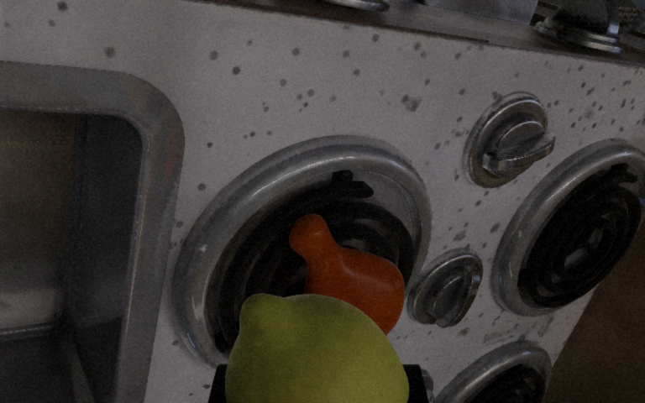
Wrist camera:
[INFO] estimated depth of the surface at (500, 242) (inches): 13.7
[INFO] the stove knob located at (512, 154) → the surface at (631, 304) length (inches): 8.8
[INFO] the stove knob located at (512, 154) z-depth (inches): 11.1
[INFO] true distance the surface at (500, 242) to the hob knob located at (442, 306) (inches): 2.2
